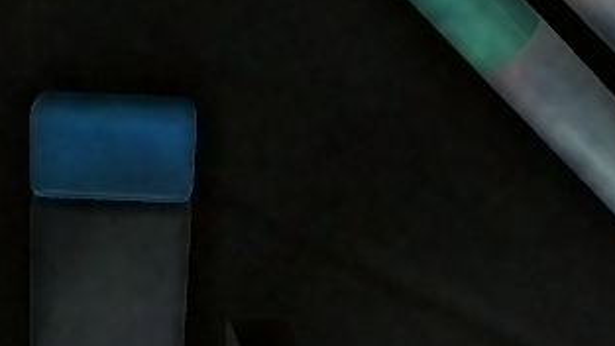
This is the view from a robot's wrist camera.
Give the depth of the teal pen seen at (549,93) relative to the camera. Give it in inches. Leave out the unit.
4.4
need distance the teal pen seen at (549,93) to the surface at (242,315)
Give it in inches. Leave out the unit.
1.7
What's the range from the camera to the surface at (132,299), in inches? Leave out the unit.
4.5
I want to know how far the surface at (132,97) is from the surface at (425,244). Give it in inches. Leave out the unit.
1.6
Determine whether the surface at (586,124) is located at a distance greater than 7.2 inches from the camera.
No
How far is the surface at (425,244) from where the picture was taken, in inches? Leave out the unit.
4.9
How far is the surface at (132,299) to the surface at (586,124), in inches? Leave out the unit.
2.1
